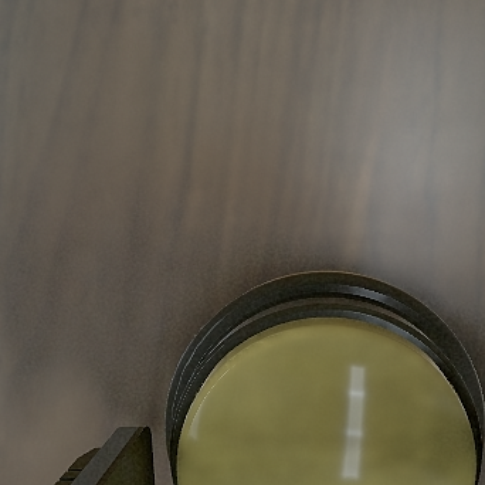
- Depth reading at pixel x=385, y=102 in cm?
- The camera is 15.2 cm from pixel x=385, y=102.
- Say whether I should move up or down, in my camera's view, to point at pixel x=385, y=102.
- Up, in the image.
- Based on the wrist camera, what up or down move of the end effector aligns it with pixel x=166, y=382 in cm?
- Looks like 1.2 cm up.
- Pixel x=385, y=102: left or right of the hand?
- Should be right.
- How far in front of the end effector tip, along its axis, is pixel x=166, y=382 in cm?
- 1.7 cm from the fingertips.
